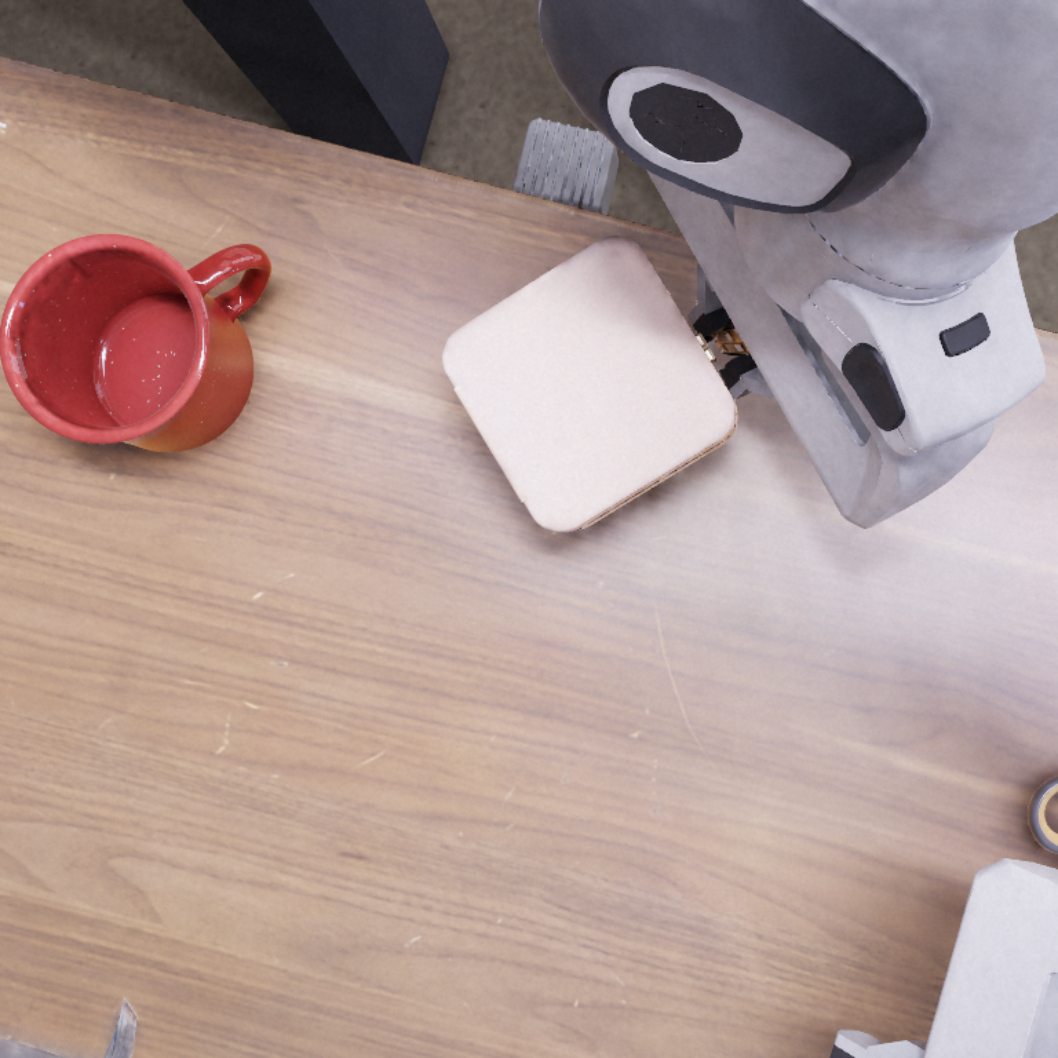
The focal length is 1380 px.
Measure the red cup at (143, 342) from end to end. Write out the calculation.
Real size ~ 11.1 cm
Edge pixels: (0, 332), (251, 351)
Apparent size = sqrt((251 - 0)**2 + (351 - 332)**2) = 252 px
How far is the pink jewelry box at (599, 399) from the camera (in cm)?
58.3
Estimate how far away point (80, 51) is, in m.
1.603
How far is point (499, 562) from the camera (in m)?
0.669
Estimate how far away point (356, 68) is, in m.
1.297
